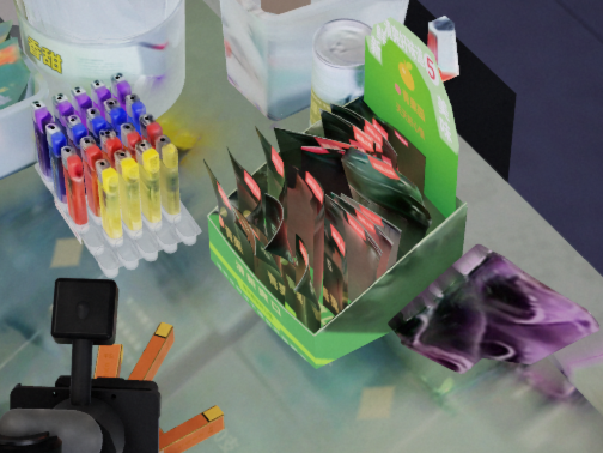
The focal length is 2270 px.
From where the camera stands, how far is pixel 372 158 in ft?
5.40

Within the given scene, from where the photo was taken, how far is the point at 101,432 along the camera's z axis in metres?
1.50

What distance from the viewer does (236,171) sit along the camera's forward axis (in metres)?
1.70

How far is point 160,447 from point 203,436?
1.47 inches

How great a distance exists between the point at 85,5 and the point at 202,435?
0.34 metres

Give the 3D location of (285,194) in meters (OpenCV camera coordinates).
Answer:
(-0.012, -0.024, 1.688)

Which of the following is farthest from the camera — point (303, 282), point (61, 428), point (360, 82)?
point (360, 82)

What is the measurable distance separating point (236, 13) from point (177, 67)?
0.237 feet

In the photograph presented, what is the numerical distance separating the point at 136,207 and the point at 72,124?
0.267 ft

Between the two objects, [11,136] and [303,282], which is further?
[11,136]

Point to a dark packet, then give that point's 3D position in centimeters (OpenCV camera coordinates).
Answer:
(280,192), at (-1.6, -2.6, 170.9)

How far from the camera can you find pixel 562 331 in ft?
5.51

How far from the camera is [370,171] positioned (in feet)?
5.44

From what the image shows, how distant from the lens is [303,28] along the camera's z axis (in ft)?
5.87

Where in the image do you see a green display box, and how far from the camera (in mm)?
(414, 109), 1658 mm

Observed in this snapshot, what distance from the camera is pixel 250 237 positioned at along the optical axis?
1.68 meters

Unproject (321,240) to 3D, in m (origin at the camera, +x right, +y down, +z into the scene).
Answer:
(0.015, 0.010, 1.679)

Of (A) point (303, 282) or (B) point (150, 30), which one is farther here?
(B) point (150, 30)

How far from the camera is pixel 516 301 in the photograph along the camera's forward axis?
5.517 ft
